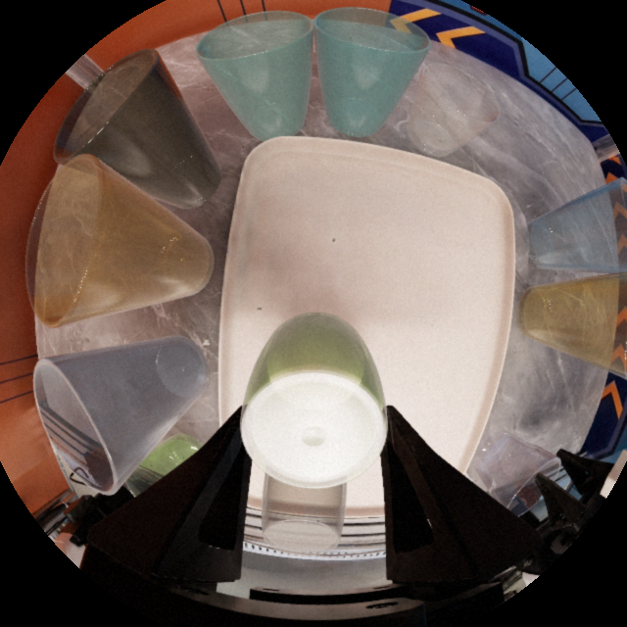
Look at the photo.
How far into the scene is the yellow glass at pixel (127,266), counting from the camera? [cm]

8.3cm

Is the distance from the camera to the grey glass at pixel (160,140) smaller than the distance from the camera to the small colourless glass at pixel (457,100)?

Yes

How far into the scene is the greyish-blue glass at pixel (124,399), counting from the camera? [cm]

8.9cm

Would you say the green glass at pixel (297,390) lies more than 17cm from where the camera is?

No

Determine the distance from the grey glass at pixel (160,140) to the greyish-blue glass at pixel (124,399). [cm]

14.2cm

